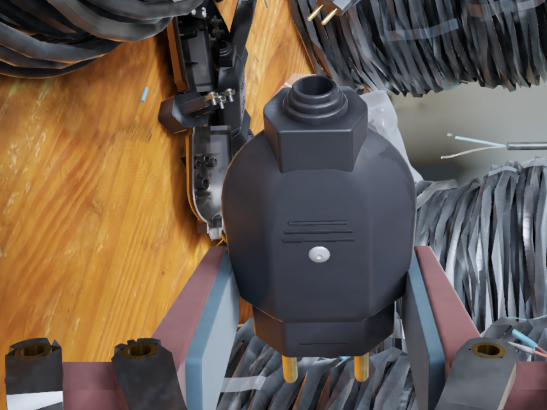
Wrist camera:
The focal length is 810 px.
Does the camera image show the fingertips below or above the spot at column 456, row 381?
The fingertips appear above the spot at column 456, row 381 in the camera image.

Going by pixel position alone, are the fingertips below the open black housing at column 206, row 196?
Yes.

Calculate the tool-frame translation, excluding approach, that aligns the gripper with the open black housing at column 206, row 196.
Move 3.2 in left and 2.7 in down.

